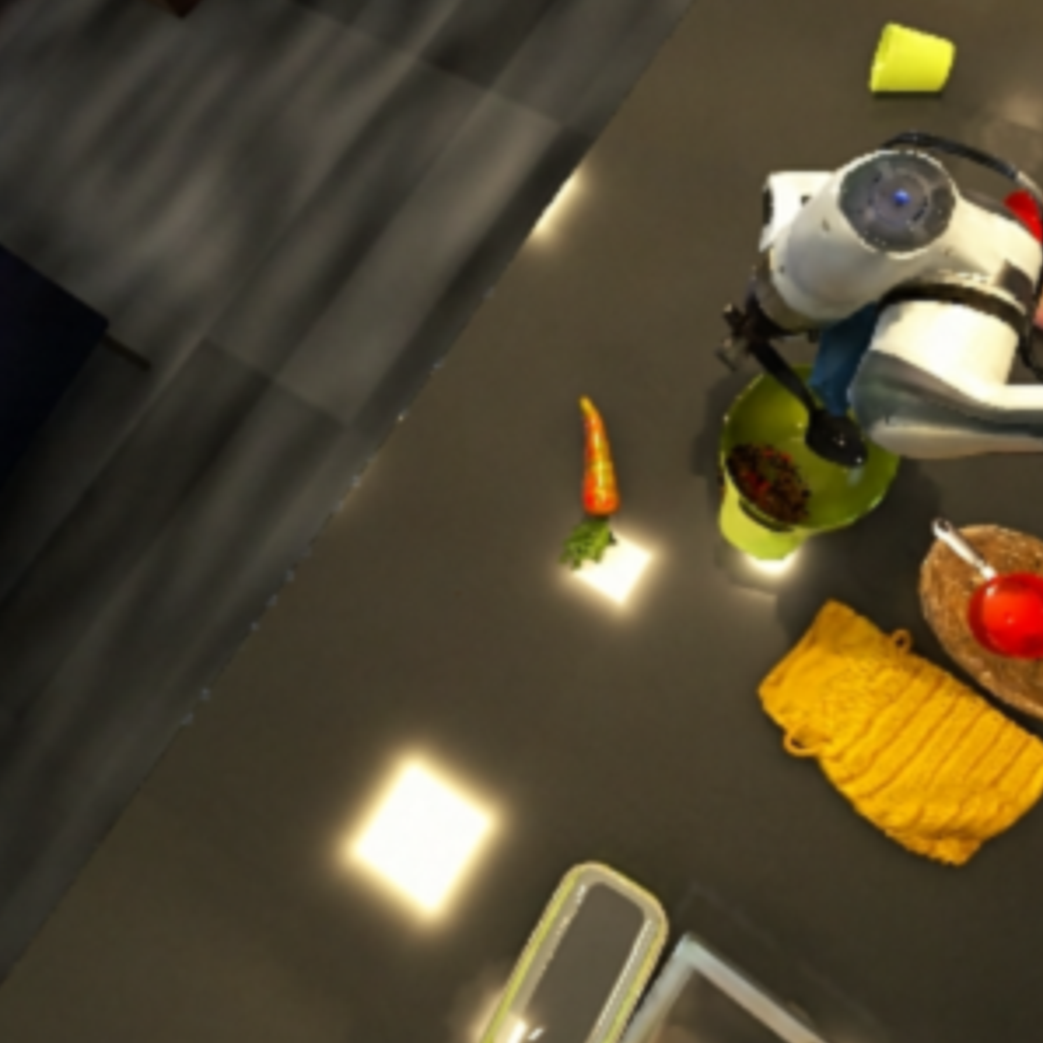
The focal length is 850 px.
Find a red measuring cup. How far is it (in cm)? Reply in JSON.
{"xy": [1030, 603], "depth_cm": 89.9}
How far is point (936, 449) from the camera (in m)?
0.587
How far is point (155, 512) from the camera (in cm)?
211.2
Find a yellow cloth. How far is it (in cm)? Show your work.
Pixel: (894, 764)
Endpoints: (851, 801), (951, 675)
Size in the image = sqrt((951 - 851)^2 + (801 - 675)^2) = 161 px
True size ≈ 16.8 cm
Depth = focal length * true size / size in the image = 850 * 16.8 / 161 = 88.7 cm
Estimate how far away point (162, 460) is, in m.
2.150
